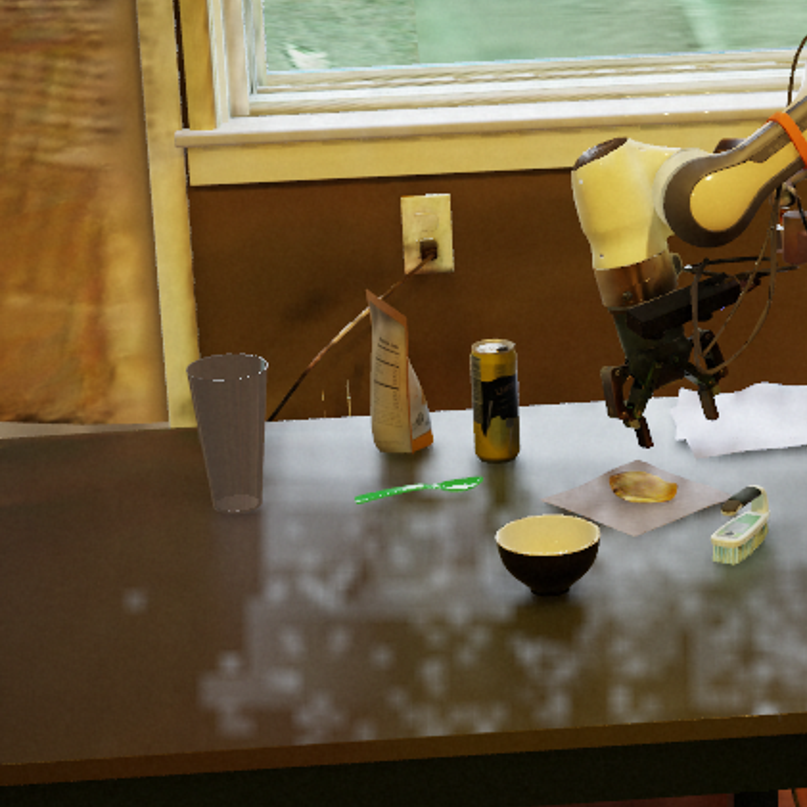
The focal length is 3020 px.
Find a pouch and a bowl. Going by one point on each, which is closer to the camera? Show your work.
Pouch: at (395, 424), depth ≈ 371.6 cm
Bowl: at (566, 551), depth ≈ 336.1 cm
Comparison: 336.1 < 371.6
Answer: bowl
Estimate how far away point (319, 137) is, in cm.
429.7
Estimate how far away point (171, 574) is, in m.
3.41
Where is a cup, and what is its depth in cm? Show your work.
Position in the image: (219, 390)
Edges: (227, 354), (227, 513)
Span in the image = 513 - 354 = 159 px
True span ≈ 18.9 cm
Distance from the camera = focal length * true span / span in the image = 3020 * 18.9 / 159 = 359.0 cm
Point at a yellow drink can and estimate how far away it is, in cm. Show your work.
Position in the image: (495, 378)
Edges: (492, 339), (498, 463)
Span in the image = sqrt((498 - 492)^2 + (463 - 339)^2) = 124 px
True span ≈ 15.2 cm
Distance from the camera = focal length * true span / span in the image = 3020 * 15.2 / 124 = 370.2 cm
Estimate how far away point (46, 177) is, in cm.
433.7
